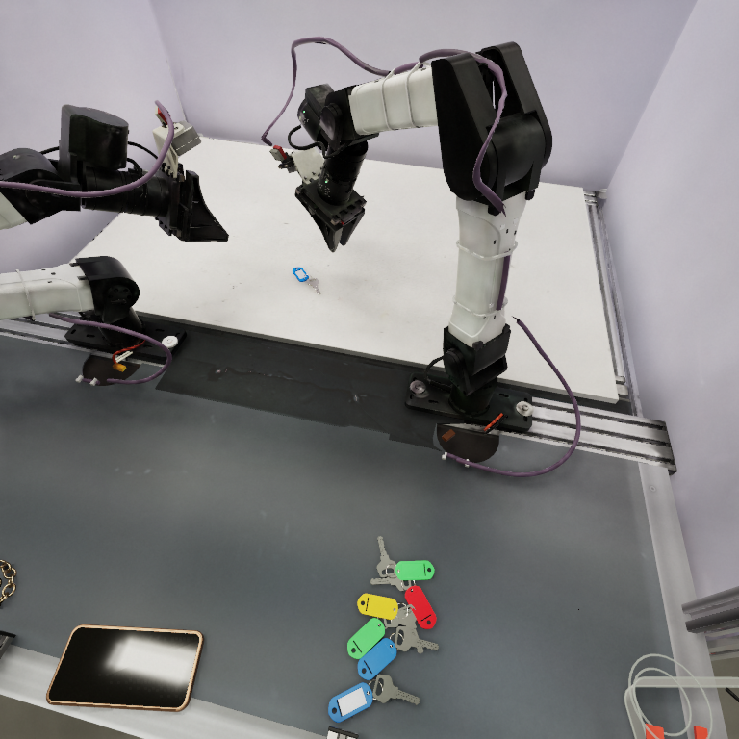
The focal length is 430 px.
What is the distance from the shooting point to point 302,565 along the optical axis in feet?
1.801

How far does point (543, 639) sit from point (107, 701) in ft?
1.586

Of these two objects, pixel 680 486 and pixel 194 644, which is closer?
pixel 194 644

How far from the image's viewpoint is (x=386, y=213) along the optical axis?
3.449ft

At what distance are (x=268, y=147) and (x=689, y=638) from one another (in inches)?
54.62

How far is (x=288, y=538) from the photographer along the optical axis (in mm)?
569

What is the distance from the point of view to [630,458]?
656 millimetres

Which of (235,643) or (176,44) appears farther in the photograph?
(176,44)

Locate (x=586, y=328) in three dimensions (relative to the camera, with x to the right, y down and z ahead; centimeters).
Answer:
(41.4, -7.8, 82.0)

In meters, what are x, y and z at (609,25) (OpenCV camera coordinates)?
(0.504, -0.723, 0.904)

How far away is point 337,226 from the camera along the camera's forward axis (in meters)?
0.734

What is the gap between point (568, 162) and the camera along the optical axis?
1.125m

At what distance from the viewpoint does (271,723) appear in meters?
0.452

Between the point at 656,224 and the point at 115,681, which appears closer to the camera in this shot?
the point at 115,681

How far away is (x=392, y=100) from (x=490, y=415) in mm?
452

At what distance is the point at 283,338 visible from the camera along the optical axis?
0.791 metres

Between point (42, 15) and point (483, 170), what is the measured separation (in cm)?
96.8

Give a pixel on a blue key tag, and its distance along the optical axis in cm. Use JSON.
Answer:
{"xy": [378, 660], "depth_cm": 48.5}
